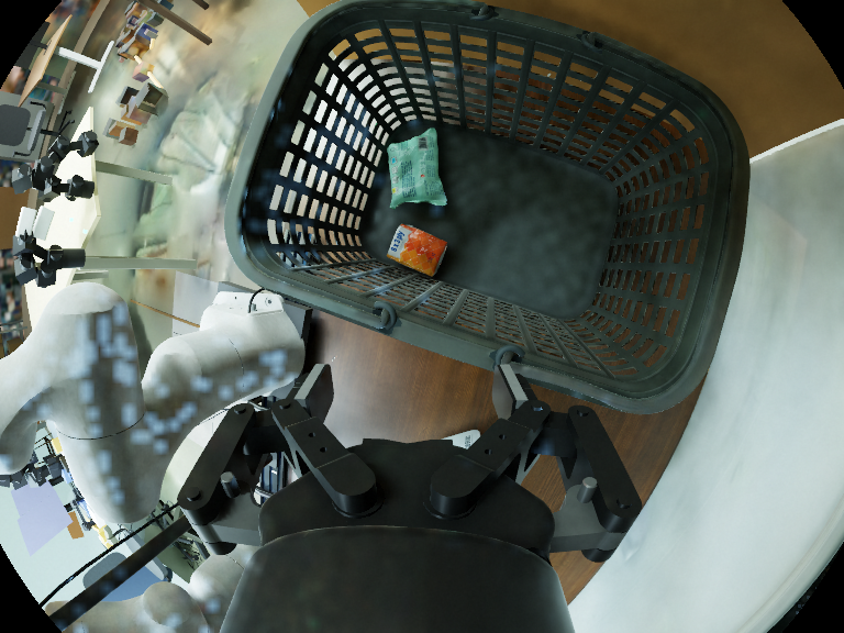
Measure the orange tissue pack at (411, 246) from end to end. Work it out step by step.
Physical size ~ 7.5 cm
Opposite edges: (393, 238), (441, 260)
Size in the image = sqrt((441 - 393)**2 + (260 - 238)**2) = 53 px
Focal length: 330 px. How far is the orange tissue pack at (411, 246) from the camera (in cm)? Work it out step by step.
Distance from the camera = focal length * physical size / size in the image = 330 * 7.5 / 53 = 46.7 cm
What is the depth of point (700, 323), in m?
0.20
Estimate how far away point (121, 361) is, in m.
0.20
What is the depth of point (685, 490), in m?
0.39
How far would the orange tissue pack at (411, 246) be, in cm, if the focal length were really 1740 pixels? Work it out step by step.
Distance from the camera = focal length * physical size / size in the image = 1740 * 7.5 / 53 = 246.2 cm
